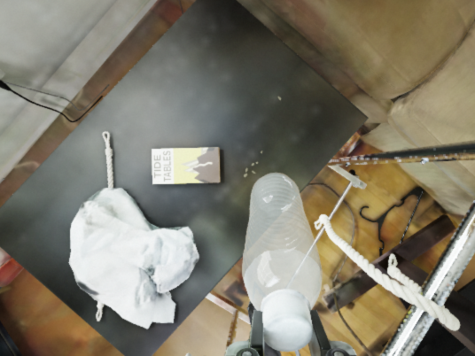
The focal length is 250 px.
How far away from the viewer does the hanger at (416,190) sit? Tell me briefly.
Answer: It's 1117 mm away.
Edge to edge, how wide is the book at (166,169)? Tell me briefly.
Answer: Roughly 91 mm.
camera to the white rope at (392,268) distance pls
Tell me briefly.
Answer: Close to 392 mm.
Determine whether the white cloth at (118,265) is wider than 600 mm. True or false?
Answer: False
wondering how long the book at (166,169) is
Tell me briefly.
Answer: close to 172 mm
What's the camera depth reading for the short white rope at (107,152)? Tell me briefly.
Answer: I'd estimate 634 mm.
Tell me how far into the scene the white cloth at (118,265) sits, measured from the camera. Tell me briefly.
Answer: Roughly 589 mm from the viewpoint.
